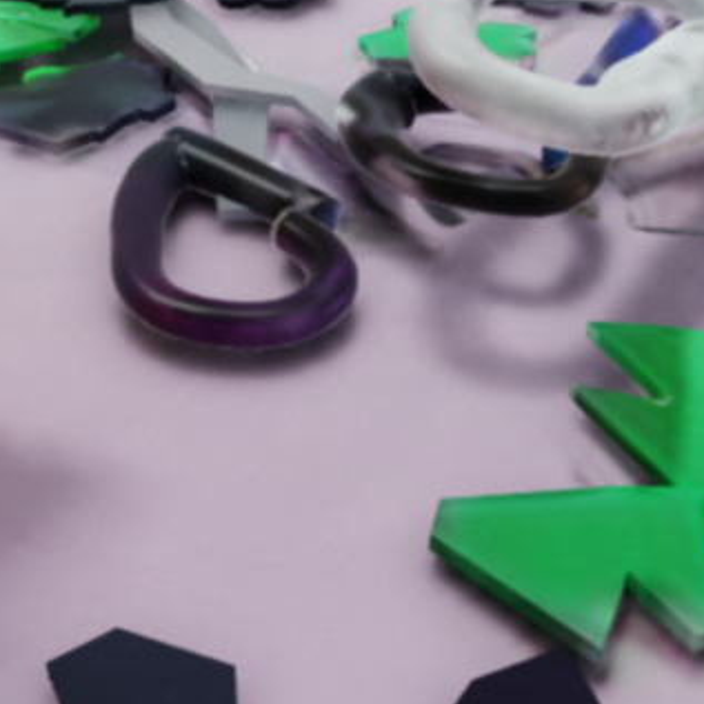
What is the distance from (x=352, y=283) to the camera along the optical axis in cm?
17.4

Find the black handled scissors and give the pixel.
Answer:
(203, 63)

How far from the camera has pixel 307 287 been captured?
0.560 ft

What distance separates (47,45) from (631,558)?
0.518ft

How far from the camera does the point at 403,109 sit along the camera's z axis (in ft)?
0.689

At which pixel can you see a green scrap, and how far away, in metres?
[551, 580], 0.128 metres

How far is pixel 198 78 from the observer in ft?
0.753

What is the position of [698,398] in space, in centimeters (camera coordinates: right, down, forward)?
(3.9, 0.5, 15.0)

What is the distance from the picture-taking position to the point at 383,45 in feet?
0.828

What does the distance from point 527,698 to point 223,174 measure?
4.13 inches

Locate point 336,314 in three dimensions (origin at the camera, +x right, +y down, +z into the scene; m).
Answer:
(-0.002, -0.005, 0.170)

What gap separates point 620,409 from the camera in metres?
0.152

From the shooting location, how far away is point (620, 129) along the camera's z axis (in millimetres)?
154

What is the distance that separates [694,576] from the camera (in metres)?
0.129
